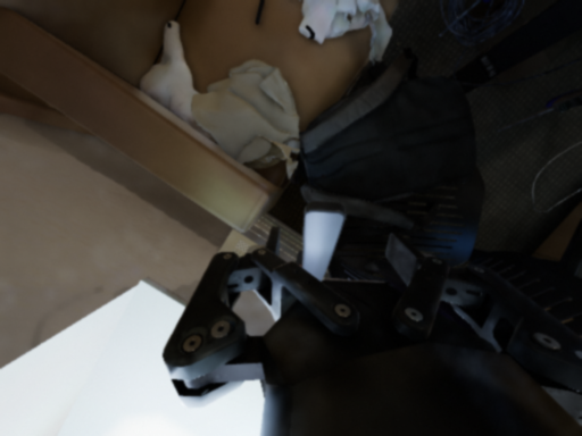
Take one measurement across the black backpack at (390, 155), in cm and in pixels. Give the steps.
True span ≈ 42.2 cm
Edge pixels: (344, 96), (437, 215)
Apparent span = √((437 - 344)² + (215 - 96)²) = 151 px
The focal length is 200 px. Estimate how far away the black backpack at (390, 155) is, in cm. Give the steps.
Distance = focal length · true span / apparent span = 200 · 42.2 / 151 = 55.9 cm
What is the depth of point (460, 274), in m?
0.11
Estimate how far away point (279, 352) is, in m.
0.06
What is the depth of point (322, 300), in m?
0.08
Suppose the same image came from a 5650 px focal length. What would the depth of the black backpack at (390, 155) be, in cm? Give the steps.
Distance = focal length · true span / apparent span = 5650 · 42.2 / 151 = 1579.0 cm
